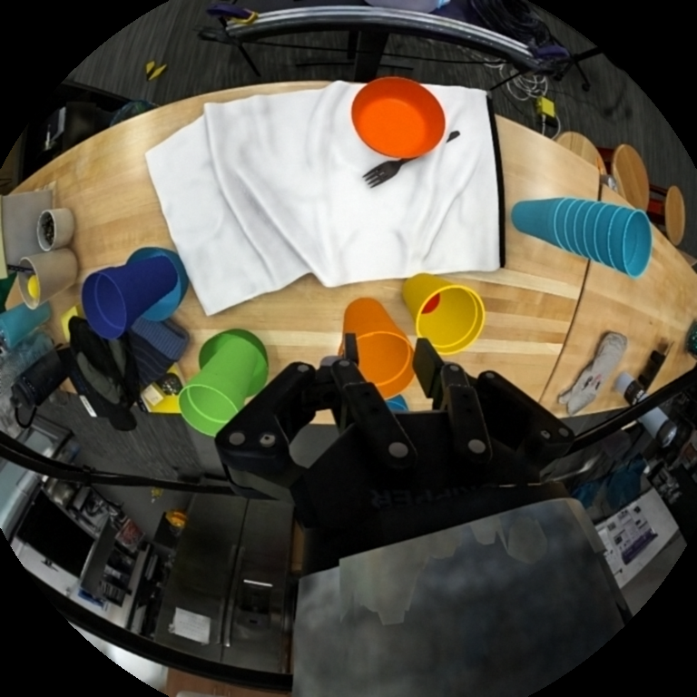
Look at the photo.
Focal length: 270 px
How far in front of the end effector tip, along its axis, is the white cloth at x=305, y=155?
Answer:
229 mm
How far forward of the tool tip is the orange bowl at x=394, y=110, along the tool axis?
Answer:
228 mm
how far forward along the tool axis is point x=203, y=230 relative to the finger tips
Answer:
235 mm
